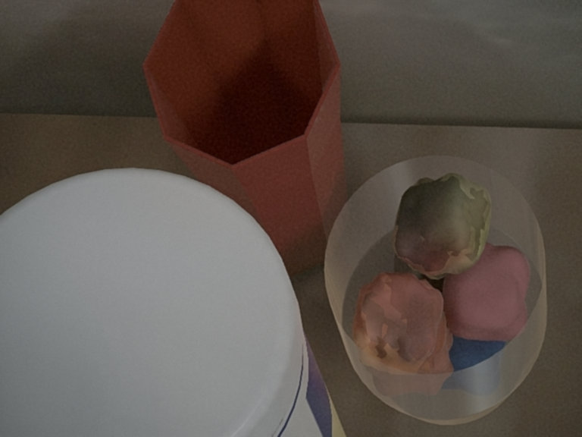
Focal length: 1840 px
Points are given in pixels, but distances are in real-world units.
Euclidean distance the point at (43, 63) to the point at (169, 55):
15.1 cm
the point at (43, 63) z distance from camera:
84.6 cm
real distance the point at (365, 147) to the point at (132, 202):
26.6 cm
